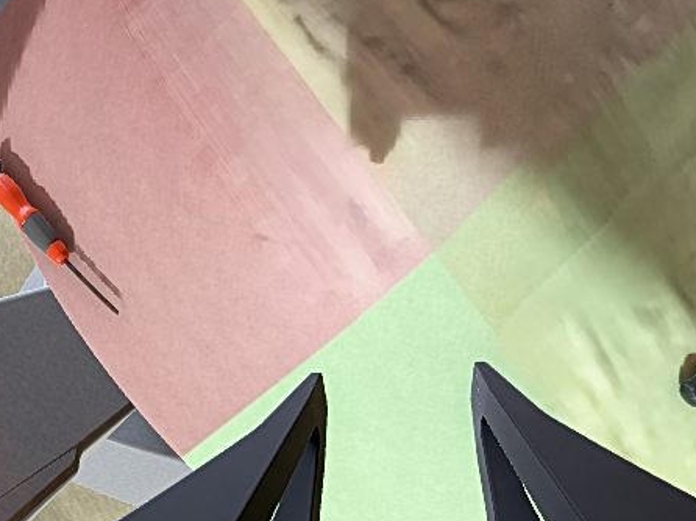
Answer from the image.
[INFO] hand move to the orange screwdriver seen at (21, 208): Left by 0.20 m, up by 0.03 m and forward by 0.08 m
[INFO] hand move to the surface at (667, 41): Right by 0.14 m, up by 0.10 m and forward by 0.11 m
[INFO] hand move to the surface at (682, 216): Right by 0.14 m, up by 0.02 m and forward by 0.08 m
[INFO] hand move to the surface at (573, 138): Right by 0.08 m, up by 0.05 m and forward by 0.10 m
